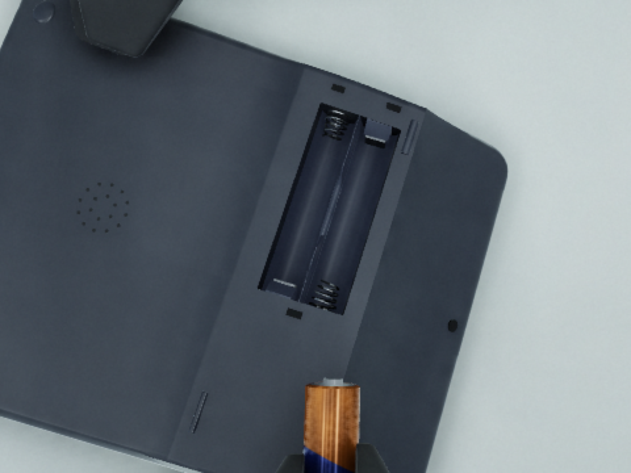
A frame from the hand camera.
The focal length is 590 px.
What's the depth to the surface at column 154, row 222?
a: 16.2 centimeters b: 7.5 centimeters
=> a: 16.2 centimeters
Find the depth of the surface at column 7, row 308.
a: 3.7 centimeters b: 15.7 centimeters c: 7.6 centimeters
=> b: 15.7 centimeters
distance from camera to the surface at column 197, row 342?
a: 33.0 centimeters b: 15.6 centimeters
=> b: 15.6 centimeters
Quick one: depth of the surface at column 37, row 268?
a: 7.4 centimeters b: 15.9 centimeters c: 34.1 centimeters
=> b: 15.9 centimeters
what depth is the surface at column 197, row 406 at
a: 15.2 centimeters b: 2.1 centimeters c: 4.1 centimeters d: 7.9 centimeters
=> a: 15.2 centimeters
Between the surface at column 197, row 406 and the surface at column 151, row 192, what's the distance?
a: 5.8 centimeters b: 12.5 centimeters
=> a: 5.8 centimeters
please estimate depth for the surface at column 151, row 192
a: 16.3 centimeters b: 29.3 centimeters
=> a: 16.3 centimeters
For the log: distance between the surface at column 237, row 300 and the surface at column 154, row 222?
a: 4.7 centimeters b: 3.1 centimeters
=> b: 3.1 centimeters
